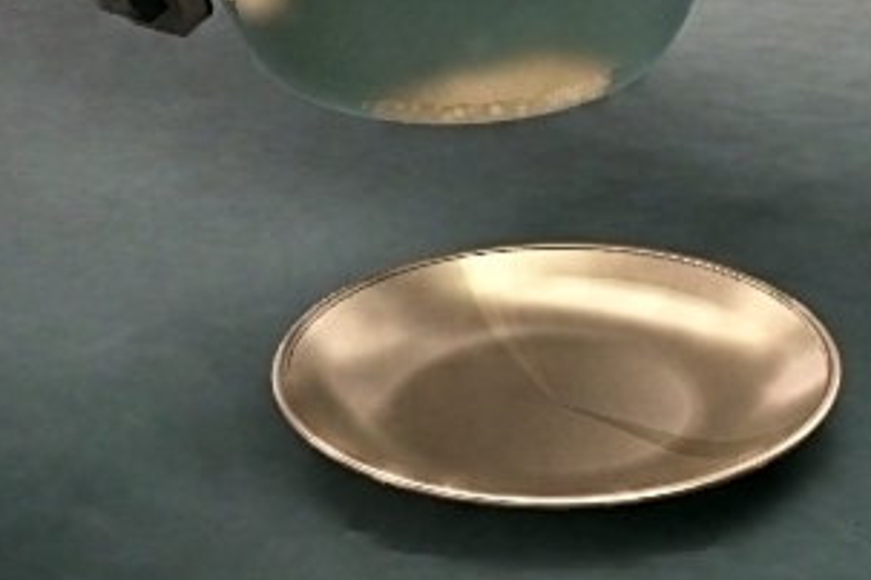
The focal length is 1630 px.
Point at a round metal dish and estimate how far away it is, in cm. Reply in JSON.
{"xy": [570, 377], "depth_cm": 41.1}
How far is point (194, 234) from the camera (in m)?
0.499
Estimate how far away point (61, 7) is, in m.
0.723
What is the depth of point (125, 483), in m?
0.374
